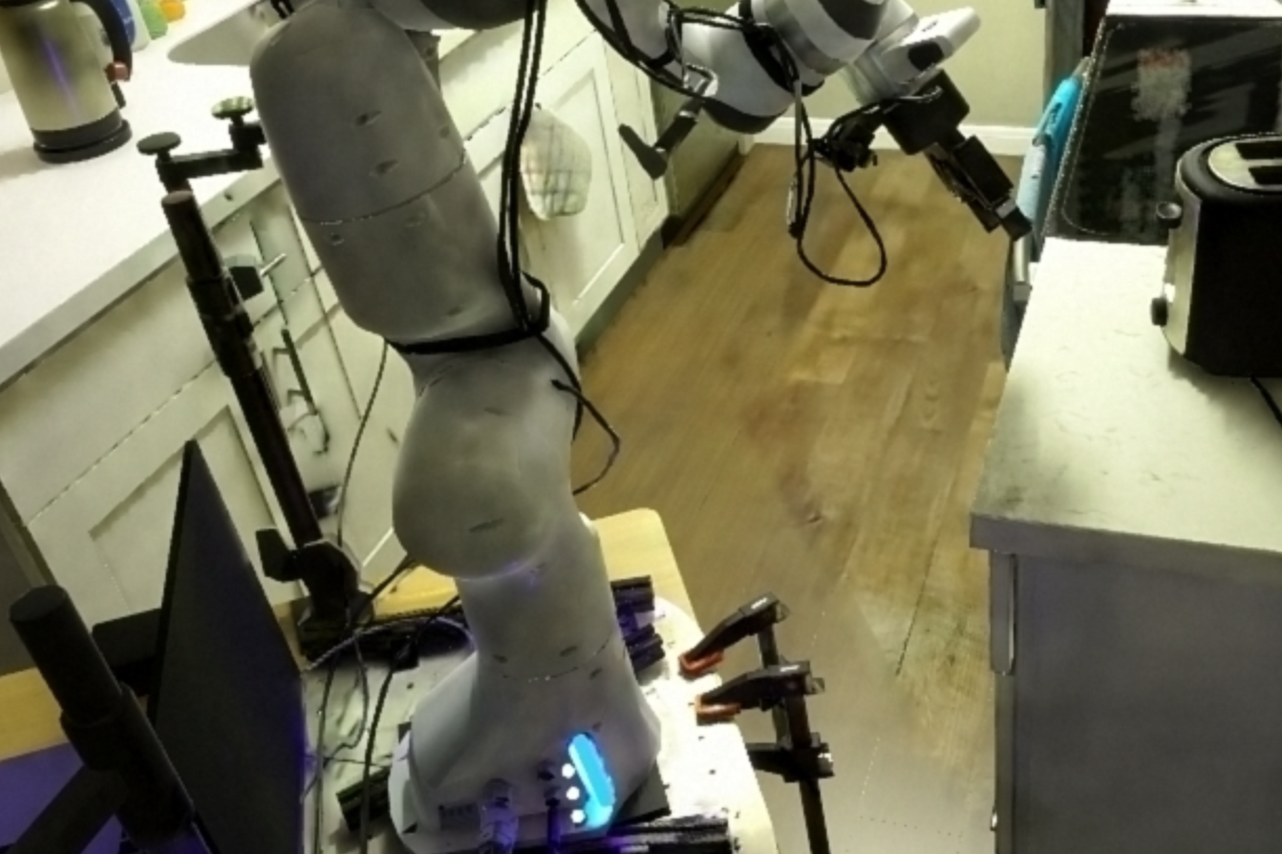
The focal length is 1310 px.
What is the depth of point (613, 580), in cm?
132.7
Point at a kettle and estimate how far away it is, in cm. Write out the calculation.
Pixel: (72, 131)
Edge pixels: (12, 85), (129, 46)
Size in the image = sqrt((129 - 12)^2 + (85 - 46)^2) = 123 px
Actual size ≈ 17.1 cm
Distance = focal length * actual size / size in the image = 1310 * 17.1 / 123 = 182.1 cm
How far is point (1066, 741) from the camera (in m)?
1.260
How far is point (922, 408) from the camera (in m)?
2.780
